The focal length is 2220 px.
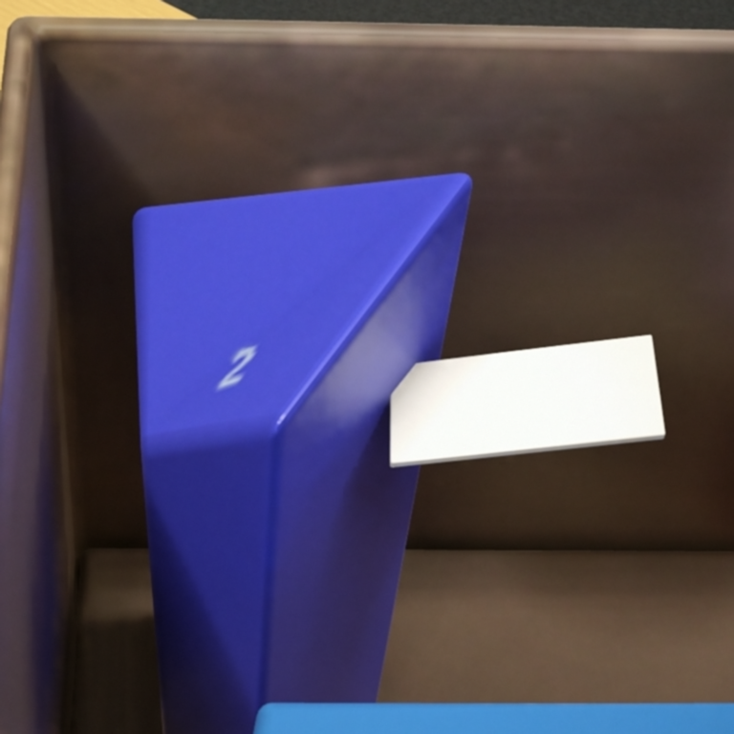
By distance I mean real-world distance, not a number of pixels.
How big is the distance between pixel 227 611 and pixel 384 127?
119 mm

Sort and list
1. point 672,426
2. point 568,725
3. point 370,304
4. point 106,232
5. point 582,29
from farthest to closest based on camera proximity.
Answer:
point 672,426 > point 106,232 > point 582,29 > point 370,304 > point 568,725

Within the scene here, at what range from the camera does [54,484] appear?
0.547 m

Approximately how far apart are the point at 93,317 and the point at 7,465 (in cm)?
13.1

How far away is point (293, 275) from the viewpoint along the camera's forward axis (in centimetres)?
46.0

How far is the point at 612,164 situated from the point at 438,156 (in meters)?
0.041

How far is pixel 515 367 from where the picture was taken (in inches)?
18.52

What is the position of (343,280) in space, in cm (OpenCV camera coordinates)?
(-0.5, -1.7, 44.5)

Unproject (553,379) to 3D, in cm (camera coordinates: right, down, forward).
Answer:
(4.0, 0.3, 46.9)

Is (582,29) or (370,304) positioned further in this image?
(582,29)

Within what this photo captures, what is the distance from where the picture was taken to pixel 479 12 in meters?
2.089

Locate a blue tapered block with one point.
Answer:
(263, 610)

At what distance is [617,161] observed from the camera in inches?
20.54

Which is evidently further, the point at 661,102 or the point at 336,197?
the point at 661,102

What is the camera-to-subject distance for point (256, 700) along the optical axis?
0.481 metres

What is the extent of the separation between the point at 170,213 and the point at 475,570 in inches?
6.70

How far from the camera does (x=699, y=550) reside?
0.636 m

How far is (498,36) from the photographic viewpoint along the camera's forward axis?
494 millimetres
